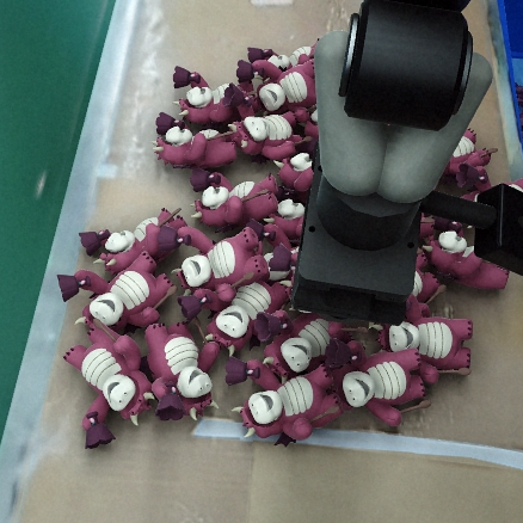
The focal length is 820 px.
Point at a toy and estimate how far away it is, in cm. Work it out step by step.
Position in the image: (265, 412)
Edges: (246, 400), (343, 408)
Apparent size = sqrt((343 - 246)^2 + (408 - 400)^2) = 97 px
Physical size: about 7.4 cm
Distance from the camera = focal length * physical size / apparent size = 820 * 7.4 / 97 = 62.6 cm
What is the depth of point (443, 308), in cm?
71.0
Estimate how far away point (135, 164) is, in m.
0.784
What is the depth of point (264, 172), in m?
0.788
